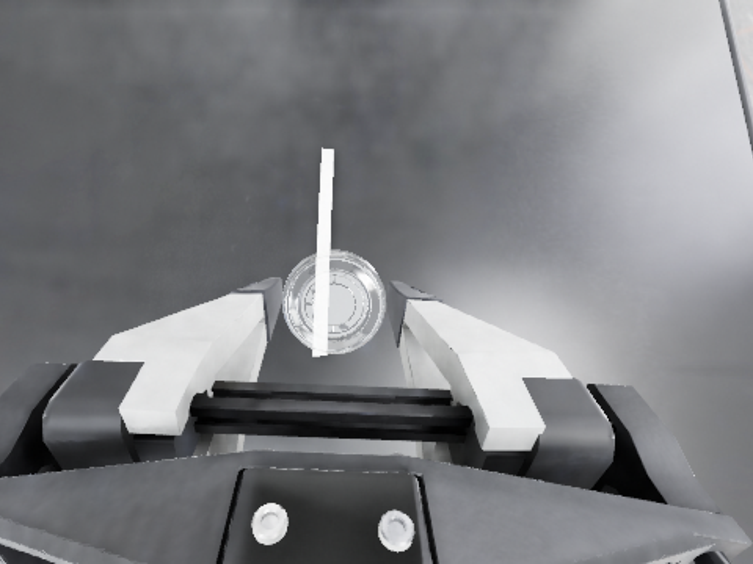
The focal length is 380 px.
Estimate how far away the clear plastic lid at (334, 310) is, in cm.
16.8
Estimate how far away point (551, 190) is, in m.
0.27
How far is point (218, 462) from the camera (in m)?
0.06
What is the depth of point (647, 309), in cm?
25.4
